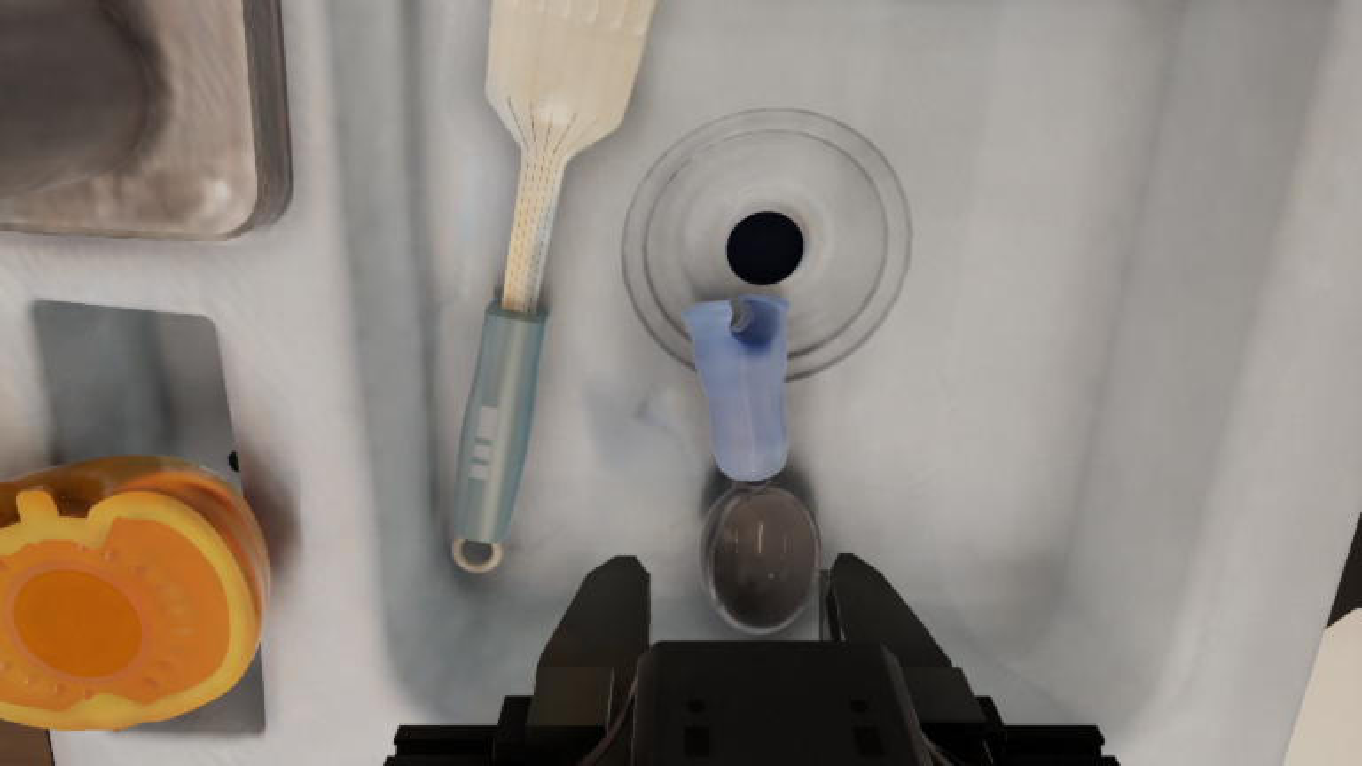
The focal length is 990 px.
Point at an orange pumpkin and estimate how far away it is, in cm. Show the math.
Location: (84, 640)
Endpoints: (134, 453), (134, 725)
Size in the image = 725 - 453 = 272 px
Physical size ≈ 4.9 cm
Depth = focal length × physical size / size in the image = 990 × 4.9 / 272 = 17.8 cm
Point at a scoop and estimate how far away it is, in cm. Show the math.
Location: (749, 545)
Endpoints: (742, 296), (764, 634)
Size in the image = √((764 - 742)² + (634 - 296)²) = 339 px
Physical size ≈ 8.4 cm
Depth = focal length × physical size / size in the image = 990 × 8.4 / 339 = 24.5 cm
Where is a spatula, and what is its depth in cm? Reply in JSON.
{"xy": [594, 50], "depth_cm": 21.7}
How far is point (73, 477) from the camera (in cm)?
17.4
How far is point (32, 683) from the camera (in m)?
0.175
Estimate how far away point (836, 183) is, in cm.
23.5
